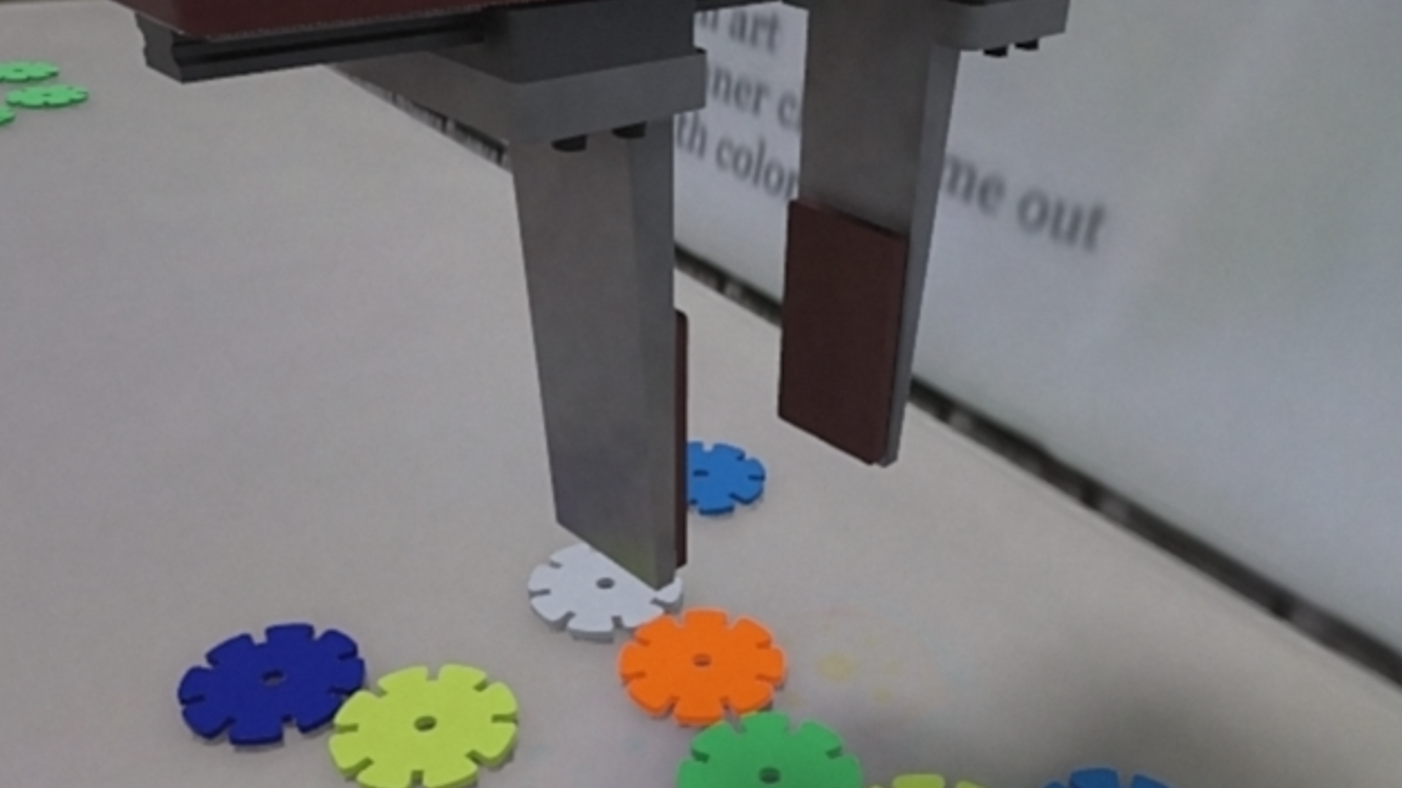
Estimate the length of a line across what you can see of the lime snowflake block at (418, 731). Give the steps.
Actual size ≈ 3.1 cm
Edge pixels: (329, 741), (503, 722)
Apparent size = sqrt((503 - 329)^2 + (741 - 722)^2) = 175 px
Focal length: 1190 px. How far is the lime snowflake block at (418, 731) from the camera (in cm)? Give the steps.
Depth = focal length * actual size / apparent size = 1190 * 3.1 / 175 = 21.1 cm
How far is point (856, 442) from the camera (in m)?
0.20
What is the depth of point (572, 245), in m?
0.15
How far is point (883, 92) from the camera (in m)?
0.18
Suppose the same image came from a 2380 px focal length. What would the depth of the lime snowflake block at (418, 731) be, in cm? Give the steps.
Depth = focal length * actual size / apparent size = 2380 * 3.1 / 175 = 42.2 cm
